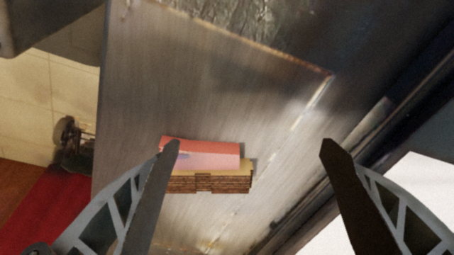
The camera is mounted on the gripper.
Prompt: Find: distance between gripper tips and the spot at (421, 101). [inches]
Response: roughly 5.3 inches

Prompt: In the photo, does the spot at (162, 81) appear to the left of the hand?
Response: yes

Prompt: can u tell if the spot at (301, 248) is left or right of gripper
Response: right

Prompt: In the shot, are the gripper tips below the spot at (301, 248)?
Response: no

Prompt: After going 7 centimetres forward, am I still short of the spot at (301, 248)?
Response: no

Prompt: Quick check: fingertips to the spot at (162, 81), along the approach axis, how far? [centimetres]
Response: roughly 7.2 centimetres

